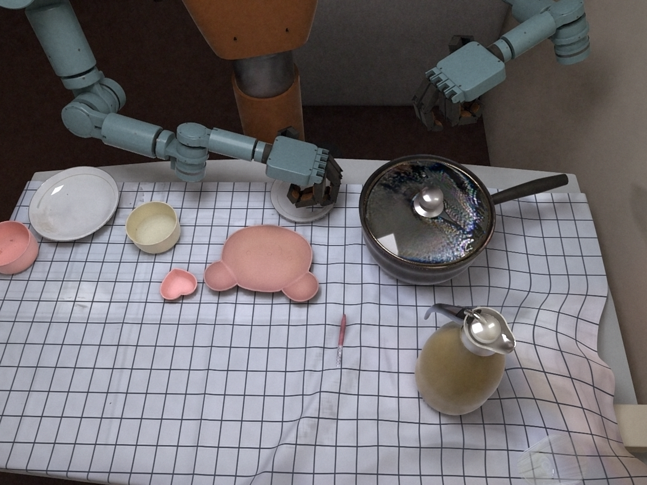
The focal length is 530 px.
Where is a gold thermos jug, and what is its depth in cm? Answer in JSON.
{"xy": [483, 343], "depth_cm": 74.7}
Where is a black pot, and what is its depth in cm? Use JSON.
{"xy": [415, 273], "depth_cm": 100.4}
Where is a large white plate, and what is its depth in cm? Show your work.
Pixel: (51, 212)
Edge pixels: (31, 224), (116, 182)
Span in the image = √((116 − 31)² + (224 − 182)²) = 95 px
True span ≈ 19.9 cm
Distance = focal length × true span ÷ span in the image = 530 × 19.9 ÷ 95 = 111.0 cm
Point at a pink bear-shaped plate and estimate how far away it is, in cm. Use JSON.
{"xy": [290, 254], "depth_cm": 112.3}
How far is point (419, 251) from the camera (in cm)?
99.0
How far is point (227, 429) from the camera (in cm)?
95.7
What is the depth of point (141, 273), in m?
1.117
